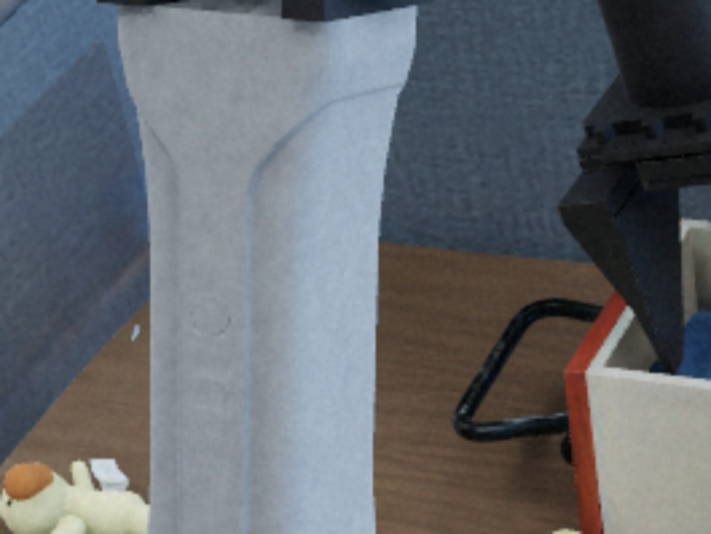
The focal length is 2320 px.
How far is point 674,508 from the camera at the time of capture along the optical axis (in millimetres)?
898

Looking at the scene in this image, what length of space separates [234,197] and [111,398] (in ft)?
1.614

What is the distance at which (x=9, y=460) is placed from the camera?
104.2 cm

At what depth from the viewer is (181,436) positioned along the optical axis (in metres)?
0.614

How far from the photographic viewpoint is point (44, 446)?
3.434 feet

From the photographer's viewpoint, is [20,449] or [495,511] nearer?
[495,511]

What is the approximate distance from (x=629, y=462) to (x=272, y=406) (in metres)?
0.323

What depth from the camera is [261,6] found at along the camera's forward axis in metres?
0.599

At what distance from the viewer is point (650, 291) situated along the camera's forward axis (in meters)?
0.874

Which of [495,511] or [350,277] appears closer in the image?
[350,277]

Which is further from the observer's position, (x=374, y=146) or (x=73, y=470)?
(x=73, y=470)

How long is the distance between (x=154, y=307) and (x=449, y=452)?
1.315 ft

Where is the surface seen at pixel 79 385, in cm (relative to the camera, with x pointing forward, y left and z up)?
(108.5, 12.8, -5.5)

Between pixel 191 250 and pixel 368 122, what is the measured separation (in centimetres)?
5.7

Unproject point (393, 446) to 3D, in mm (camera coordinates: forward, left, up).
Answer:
(1007, -16, -78)

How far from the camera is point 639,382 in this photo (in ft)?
2.863

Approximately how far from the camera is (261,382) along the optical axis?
0.602 m

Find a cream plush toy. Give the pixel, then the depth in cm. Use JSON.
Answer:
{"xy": [36, 505], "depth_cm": 97.1}
